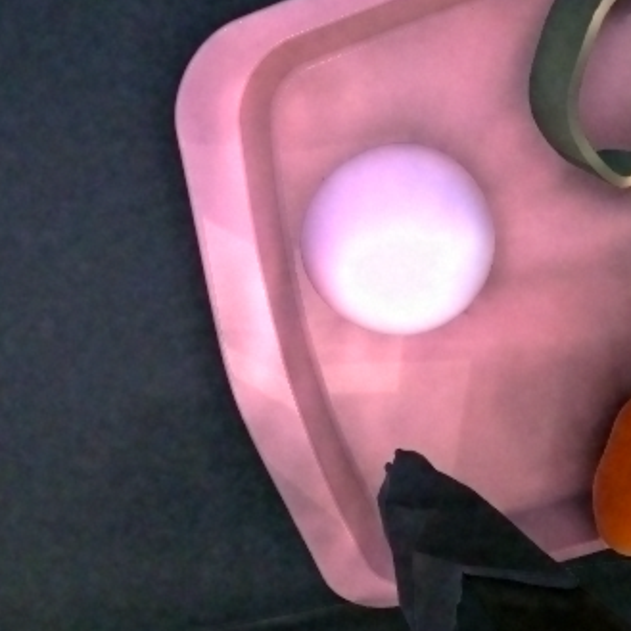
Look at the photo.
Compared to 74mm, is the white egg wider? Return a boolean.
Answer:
False
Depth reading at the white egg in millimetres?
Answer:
Approximately 153mm
